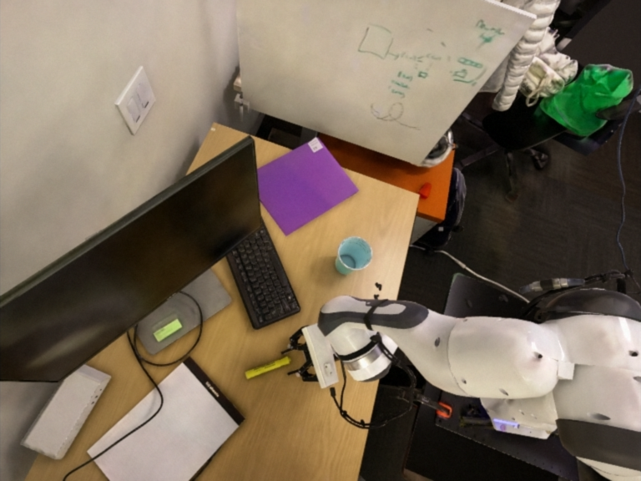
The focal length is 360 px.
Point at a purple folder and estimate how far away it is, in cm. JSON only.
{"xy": [310, 188], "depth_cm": 114.3}
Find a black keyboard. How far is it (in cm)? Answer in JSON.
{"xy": [274, 286], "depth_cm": 101.2}
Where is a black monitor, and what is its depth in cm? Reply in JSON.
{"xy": [59, 329], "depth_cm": 58.1}
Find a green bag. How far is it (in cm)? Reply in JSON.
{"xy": [608, 90], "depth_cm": 157.0}
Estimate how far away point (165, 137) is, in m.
1.04
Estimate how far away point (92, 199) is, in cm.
80.4
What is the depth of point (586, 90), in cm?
160.7
